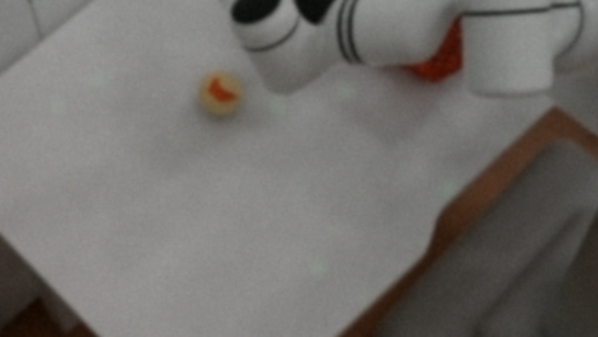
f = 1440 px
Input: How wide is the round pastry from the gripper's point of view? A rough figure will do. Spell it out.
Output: Six centimetres.
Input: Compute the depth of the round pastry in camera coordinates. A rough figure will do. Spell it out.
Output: One hundred eighty-eight centimetres.
